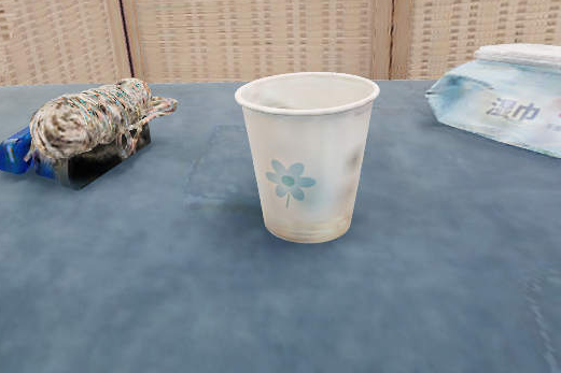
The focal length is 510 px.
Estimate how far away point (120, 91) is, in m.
0.396
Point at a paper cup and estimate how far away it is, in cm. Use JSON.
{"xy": [327, 138], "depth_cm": 25.2}
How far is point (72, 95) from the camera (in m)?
0.359
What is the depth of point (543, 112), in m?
0.374
